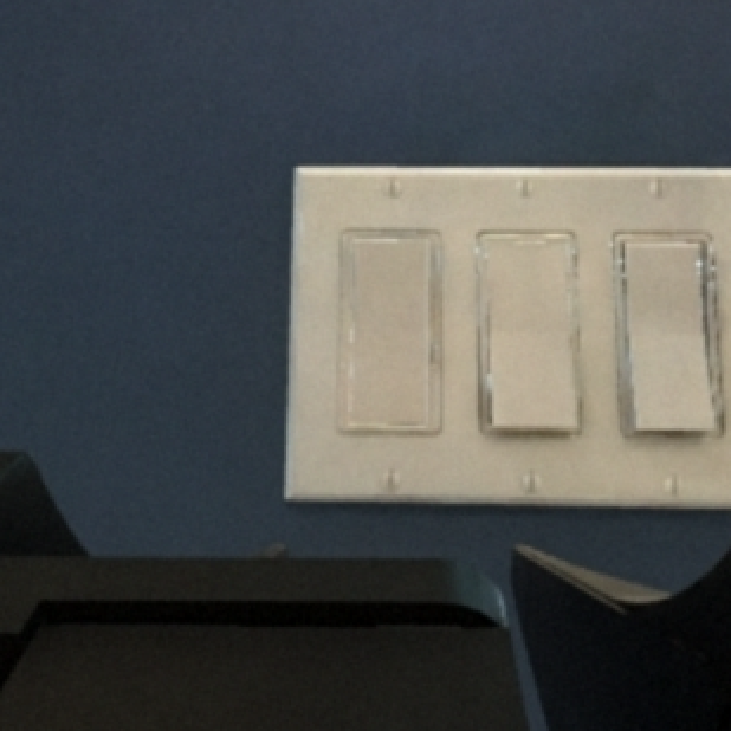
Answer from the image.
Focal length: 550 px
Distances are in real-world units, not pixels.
**Measure the point at <694, 462> to the point at <393, 495>, straight line. Round it.**
Straight line: 0.10 metres.

**Estimate depth: the switch paddle seen at <386, 346>. Round it.**
About 0.19 metres.

**I want the one farther from the camera, the point at <620, 661> or the point at <450, 344>.**
That would be the point at <450, 344>.

**What's the range from the camera to the point at <462, 696>? Round it.**
Its depth is about 0.04 metres.

**Now find how far the point at <471, 341> is from the wall light switch seen at <663, 202>. Round it.**
Looks like 0.08 metres.

